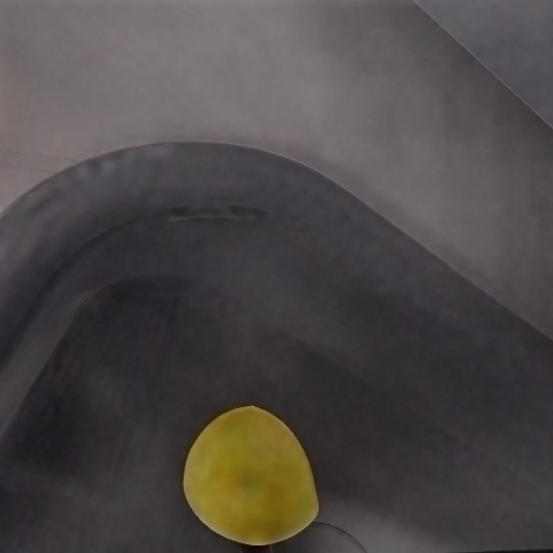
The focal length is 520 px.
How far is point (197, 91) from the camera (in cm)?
9.2
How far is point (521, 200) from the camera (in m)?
0.12
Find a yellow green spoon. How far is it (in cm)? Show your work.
Position in the image: (266, 500)
Opposite edges: (202, 431), (301, 530)
Size in the image = √((301 − 202)² + (530 − 431)²) = 140 px
Actual size ≈ 3.2 cm
Distance = focal length × actual size ÷ size in the image = 520 × 3.2 ÷ 140 = 11.9 cm
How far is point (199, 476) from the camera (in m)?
0.11
